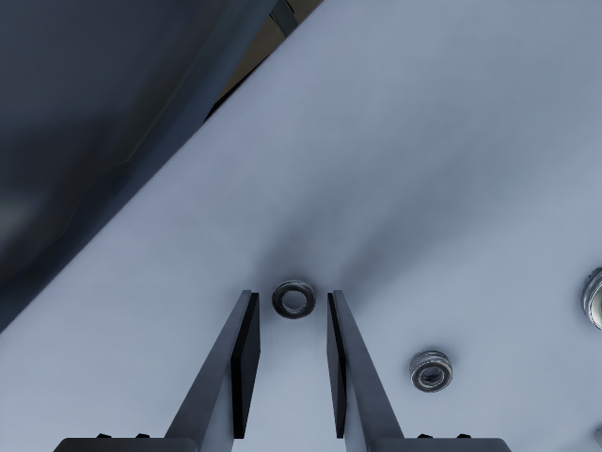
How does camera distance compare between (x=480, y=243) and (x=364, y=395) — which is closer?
(x=364, y=395)

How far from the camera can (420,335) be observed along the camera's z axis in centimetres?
18.3

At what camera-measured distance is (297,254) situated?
0.548 feet

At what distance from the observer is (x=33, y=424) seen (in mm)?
203

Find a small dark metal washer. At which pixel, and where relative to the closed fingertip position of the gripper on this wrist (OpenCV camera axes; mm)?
[284,314], offset (-4, -2, 7)

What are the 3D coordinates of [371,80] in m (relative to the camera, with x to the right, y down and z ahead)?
(0.025, -0.052, 0.141)

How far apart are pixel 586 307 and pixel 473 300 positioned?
0.047 meters

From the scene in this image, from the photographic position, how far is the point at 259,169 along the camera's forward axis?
0.502ft

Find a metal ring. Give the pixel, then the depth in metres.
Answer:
(416, 383), 0.184 metres

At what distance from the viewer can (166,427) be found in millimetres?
204

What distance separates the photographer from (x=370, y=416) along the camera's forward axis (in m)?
0.089

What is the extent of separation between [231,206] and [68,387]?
0.129 meters

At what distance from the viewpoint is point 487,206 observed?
0.521 feet

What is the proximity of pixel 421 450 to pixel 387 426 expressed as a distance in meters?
0.012

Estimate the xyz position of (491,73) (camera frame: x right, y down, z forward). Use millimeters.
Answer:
(68, -55, 140)

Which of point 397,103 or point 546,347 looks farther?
point 546,347

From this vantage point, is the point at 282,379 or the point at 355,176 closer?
the point at 355,176

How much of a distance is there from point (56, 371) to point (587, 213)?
0.250 meters

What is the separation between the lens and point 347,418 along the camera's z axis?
113mm
